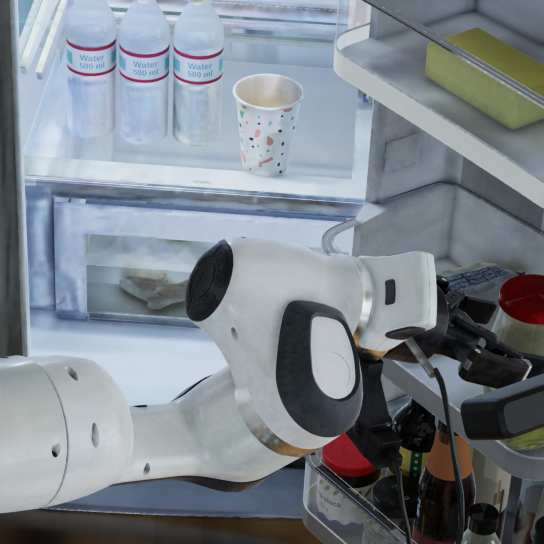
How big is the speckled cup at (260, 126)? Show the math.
True size ≈ 12.7 cm
Edge pixels: (249, 173), (273, 73)
Size in the image = √((273 - 249)² + (173 - 73)²) = 103 px
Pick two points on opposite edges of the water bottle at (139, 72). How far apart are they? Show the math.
True size ≈ 6.2 cm
Edge pixels: (119, 72), (168, 72)
Size in the image = 168 - 119 = 49 px
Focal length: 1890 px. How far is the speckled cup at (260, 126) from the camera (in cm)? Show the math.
Depth = focal length × true size / size in the image = 1890 × 12.7 / 103 = 233.0 cm
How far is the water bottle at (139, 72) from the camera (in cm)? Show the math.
Depth = focal length × true size / size in the image = 1890 × 6.2 / 49 = 239.1 cm
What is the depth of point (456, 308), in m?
1.682
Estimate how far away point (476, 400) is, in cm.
133.6
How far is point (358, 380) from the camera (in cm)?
149.5
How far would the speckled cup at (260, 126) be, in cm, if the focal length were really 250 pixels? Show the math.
Depth = focal length × true size / size in the image = 250 × 12.7 / 103 = 30.8 cm
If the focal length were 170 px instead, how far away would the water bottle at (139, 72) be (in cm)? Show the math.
Depth = focal length × true size / size in the image = 170 × 6.2 / 49 = 21.5 cm
